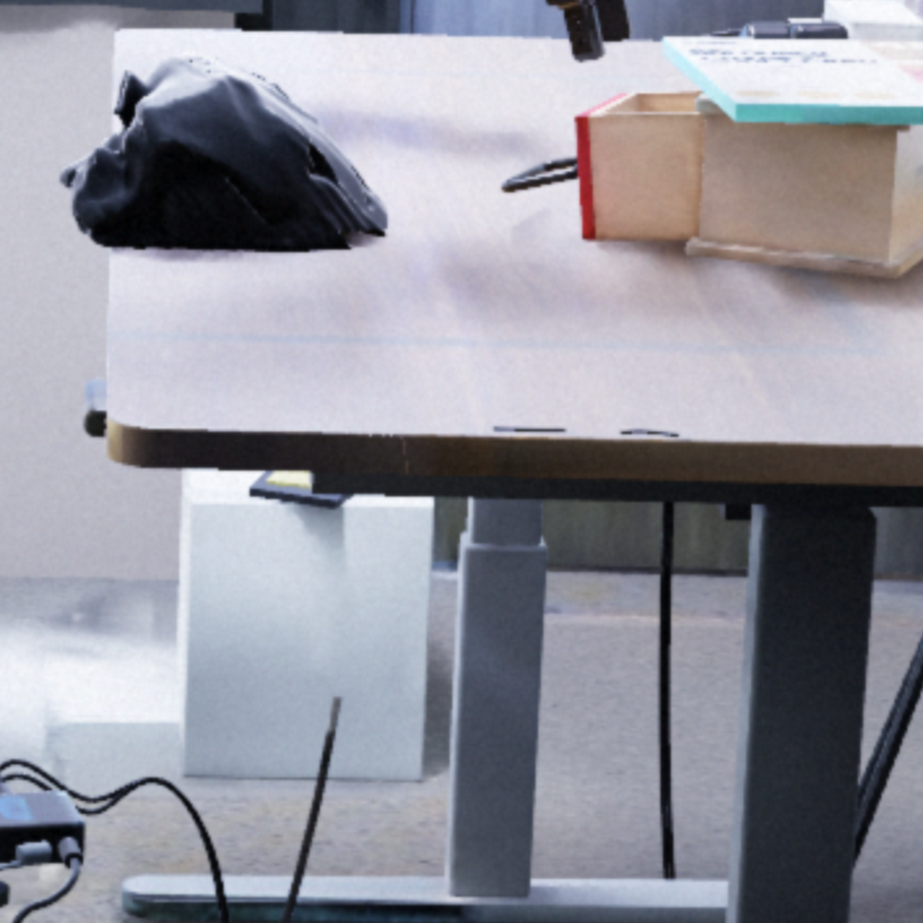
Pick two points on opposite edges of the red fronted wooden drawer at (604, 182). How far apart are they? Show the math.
Physical size: about 10.1 cm
Edges: (604, 102), (604, 241)
Size in the image = 241 - 102 = 139 px
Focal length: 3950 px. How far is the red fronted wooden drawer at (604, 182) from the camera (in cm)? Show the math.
Distance = focal length * physical size / size in the image = 3950 * 10.1 / 139 = 287.0 cm
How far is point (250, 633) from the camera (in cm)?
421.8
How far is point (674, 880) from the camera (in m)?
3.982
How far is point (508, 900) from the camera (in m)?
3.835
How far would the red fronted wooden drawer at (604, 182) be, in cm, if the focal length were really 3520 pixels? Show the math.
Distance = focal length * physical size / size in the image = 3520 * 10.1 / 139 = 255.8 cm
